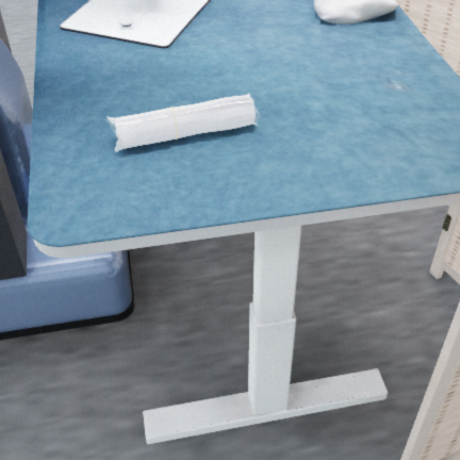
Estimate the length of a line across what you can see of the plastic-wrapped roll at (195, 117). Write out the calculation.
Real span ≈ 21.9 cm
Edge pixels: (115, 133), (255, 106)
Span in pixels = √((255 − 115)² + (133 − 106)²) = 143 px
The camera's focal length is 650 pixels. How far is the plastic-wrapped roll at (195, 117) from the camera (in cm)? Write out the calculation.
Depth = focal length × real span ÷ span in pixels = 650 × 21.9 ÷ 143 = 99.5 cm
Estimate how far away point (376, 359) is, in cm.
160.6
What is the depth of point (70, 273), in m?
1.467
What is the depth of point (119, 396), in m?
1.517
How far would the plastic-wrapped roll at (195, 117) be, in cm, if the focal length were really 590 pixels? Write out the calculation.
Depth = focal length × real span ÷ span in pixels = 590 × 21.9 ÷ 143 = 90.4 cm
